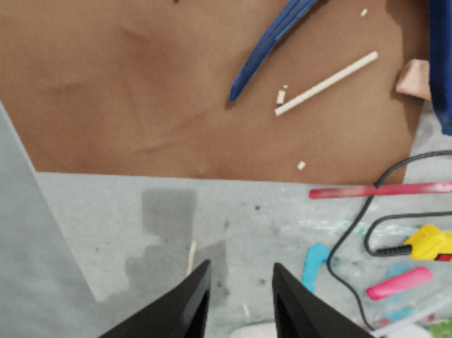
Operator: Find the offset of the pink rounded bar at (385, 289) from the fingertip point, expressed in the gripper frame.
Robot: right 154 mm, down 102 mm, forward 95 mm
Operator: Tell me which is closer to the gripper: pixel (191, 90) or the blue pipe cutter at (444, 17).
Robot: pixel (191, 90)
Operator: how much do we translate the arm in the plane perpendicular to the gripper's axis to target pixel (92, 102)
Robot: left 119 mm, up 79 mm
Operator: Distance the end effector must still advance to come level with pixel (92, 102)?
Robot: 94 mm
